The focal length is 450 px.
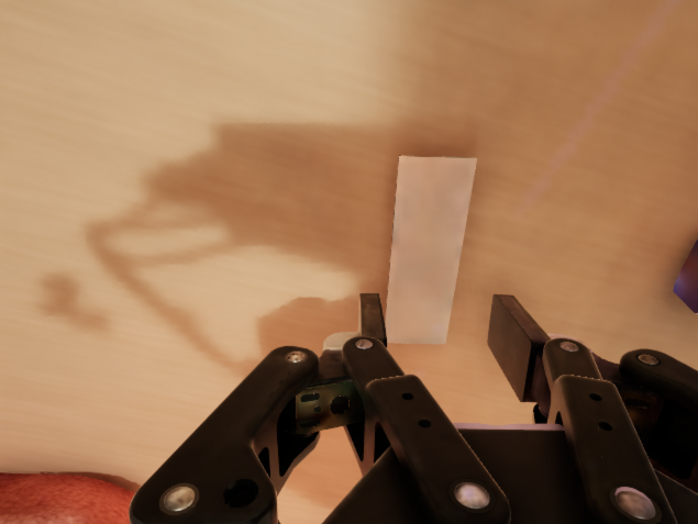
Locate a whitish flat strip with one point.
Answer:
(413,298)

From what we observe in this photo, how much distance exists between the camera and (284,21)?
14.0cm

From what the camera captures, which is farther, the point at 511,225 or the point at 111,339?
the point at 111,339

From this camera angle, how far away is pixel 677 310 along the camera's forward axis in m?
0.194

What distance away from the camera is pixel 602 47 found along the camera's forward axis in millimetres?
143

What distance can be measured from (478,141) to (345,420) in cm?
10.3

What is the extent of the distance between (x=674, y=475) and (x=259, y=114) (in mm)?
156

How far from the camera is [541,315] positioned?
195 mm

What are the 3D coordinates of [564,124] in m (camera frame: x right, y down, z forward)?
(0.074, -0.047, 0.155)

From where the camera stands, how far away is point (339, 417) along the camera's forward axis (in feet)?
0.400

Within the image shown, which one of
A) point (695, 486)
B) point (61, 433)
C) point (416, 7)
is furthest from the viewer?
point (61, 433)

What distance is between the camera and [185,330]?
199 millimetres

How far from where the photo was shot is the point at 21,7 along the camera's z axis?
138 millimetres

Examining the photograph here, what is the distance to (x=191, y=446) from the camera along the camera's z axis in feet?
0.285

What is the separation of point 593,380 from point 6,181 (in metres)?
0.199

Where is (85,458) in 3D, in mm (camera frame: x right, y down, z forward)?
(-141, 105, 242)

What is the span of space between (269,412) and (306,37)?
0.367 feet

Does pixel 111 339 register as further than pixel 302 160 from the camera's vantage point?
Yes
